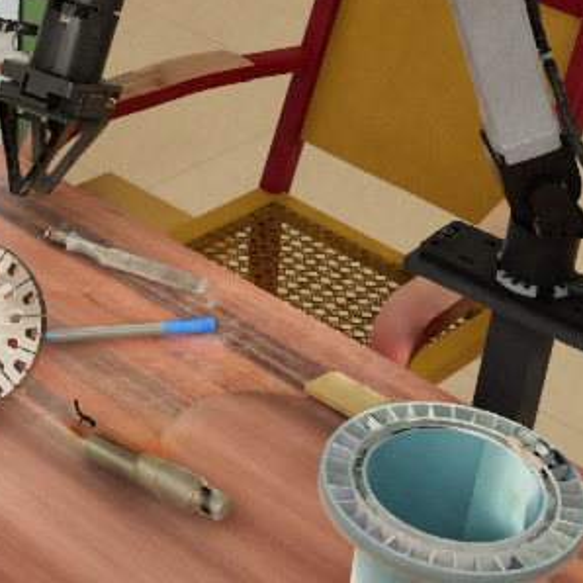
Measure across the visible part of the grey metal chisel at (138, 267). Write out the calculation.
Physical size ≈ 15.5 cm
Edge pixels: (45, 234), (206, 291)
Apparent size = √((206 - 45)² + (291 - 234)²) = 171 px
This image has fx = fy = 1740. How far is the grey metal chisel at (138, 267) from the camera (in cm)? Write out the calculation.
Depth = focal length × physical size / apparent size = 1740 × 15.5 / 171 = 157.7 cm
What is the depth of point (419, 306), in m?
1.664
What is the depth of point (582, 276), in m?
1.515
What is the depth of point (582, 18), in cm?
190.2
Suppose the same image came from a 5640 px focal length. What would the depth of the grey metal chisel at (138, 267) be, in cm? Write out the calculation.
Depth = focal length × physical size / apparent size = 5640 × 15.5 / 171 = 511.2 cm
